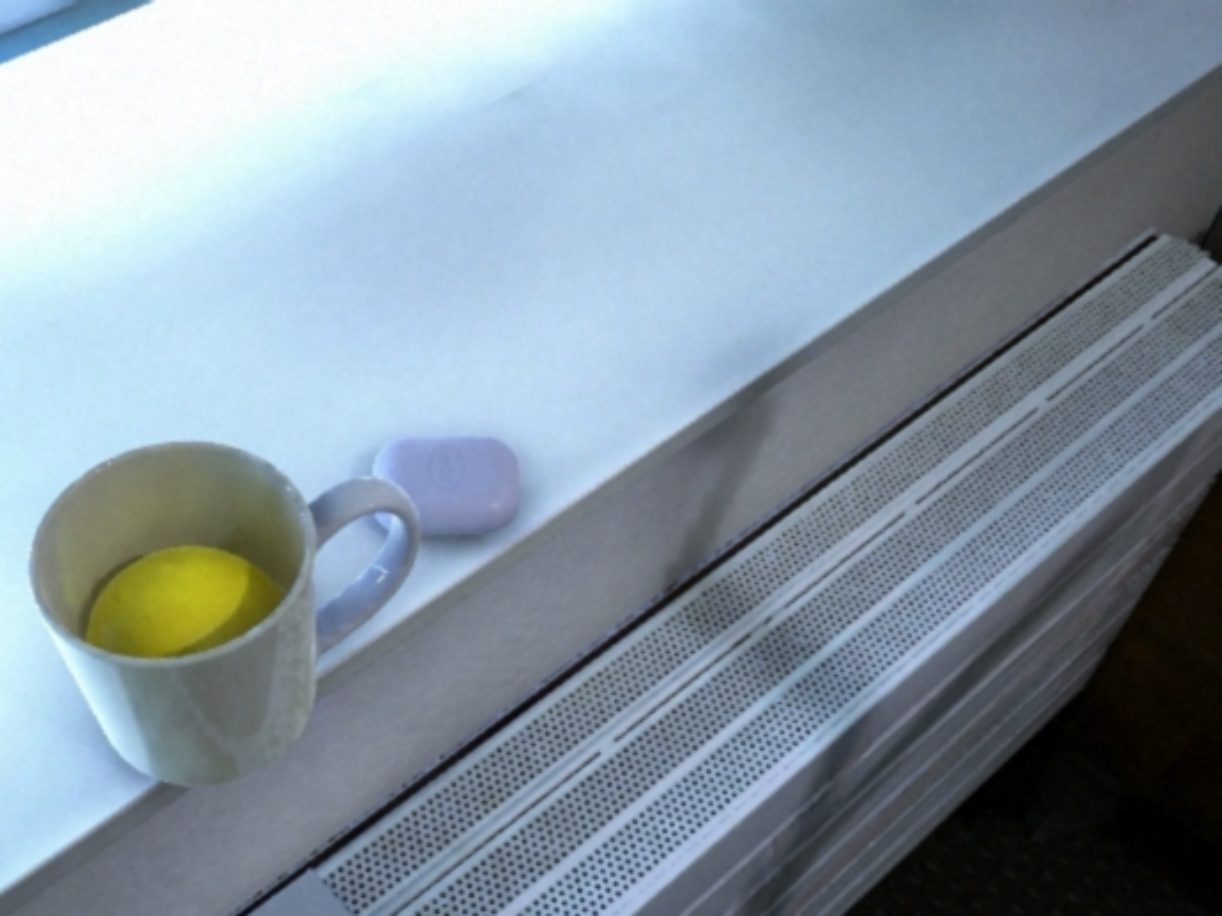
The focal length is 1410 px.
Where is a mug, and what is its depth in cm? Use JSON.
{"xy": [95, 523], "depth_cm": 48.5}
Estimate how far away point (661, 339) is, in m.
0.66
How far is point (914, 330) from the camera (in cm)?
79.5
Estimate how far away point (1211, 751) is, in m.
1.18
